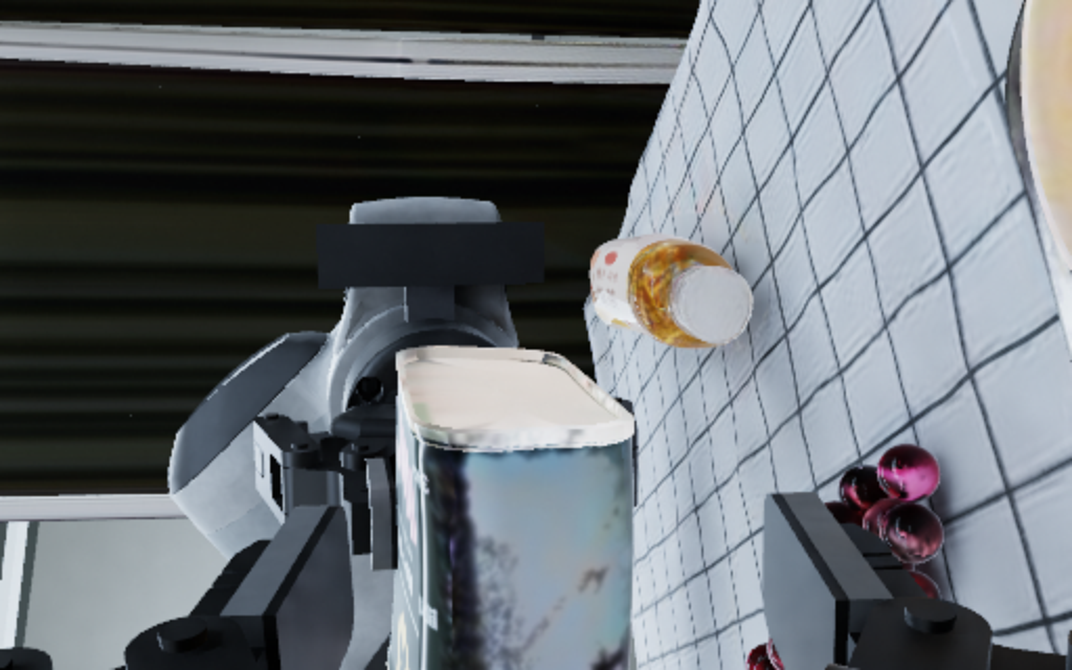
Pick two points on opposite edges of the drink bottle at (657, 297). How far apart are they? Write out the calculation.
Actual size: about 5.8 cm
Endpoints: (653, 338), (664, 234)
Size in the image = sqrt((664 - 653)^2 + (338 - 234)^2) = 105 px
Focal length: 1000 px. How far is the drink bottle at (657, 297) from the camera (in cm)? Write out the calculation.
Distance from the camera = focal length * actual size / size in the image = 1000 * 5.8 / 105 = 55.2 cm
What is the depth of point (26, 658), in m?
0.105
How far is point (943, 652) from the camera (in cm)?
9.9
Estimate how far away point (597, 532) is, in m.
0.202
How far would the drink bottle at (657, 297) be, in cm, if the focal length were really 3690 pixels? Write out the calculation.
Distance from the camera = focal length * actual size / size in the image = 3690 * 5.8 / 105 = 203.8 cm
